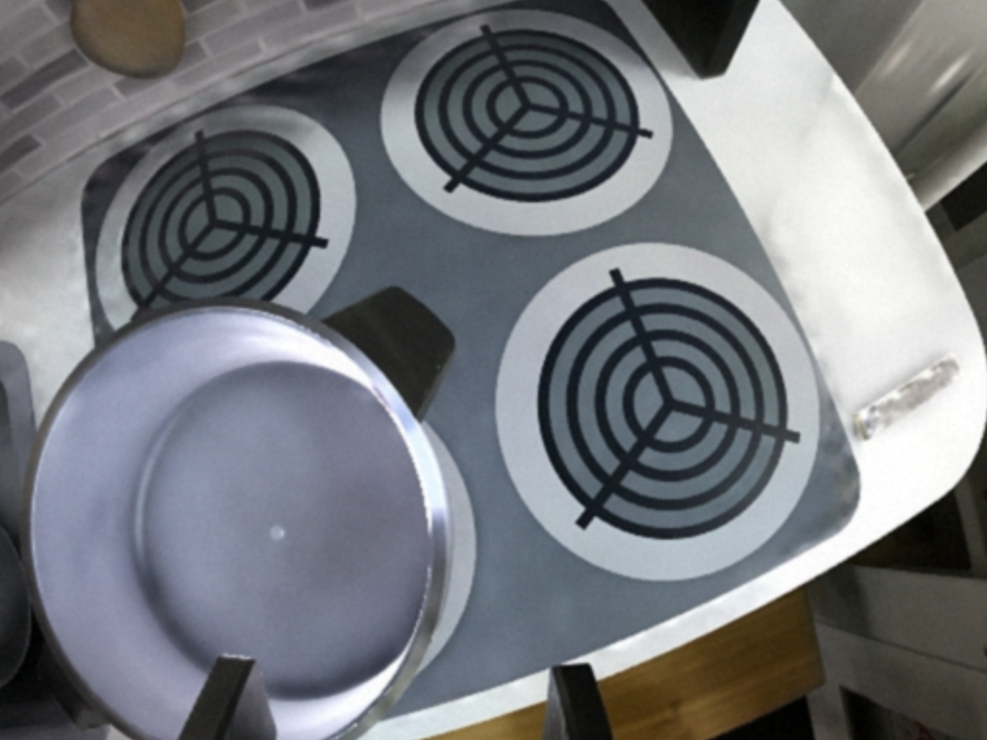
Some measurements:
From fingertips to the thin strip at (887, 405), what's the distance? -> 0.194m
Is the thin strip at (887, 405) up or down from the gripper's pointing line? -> up
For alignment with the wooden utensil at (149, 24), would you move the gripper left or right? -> left
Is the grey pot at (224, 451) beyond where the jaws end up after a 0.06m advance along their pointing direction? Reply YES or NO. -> YES
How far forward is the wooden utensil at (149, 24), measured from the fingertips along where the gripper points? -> 0.135m
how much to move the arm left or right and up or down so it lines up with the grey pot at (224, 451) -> left by 0.072m, up by 0.001m
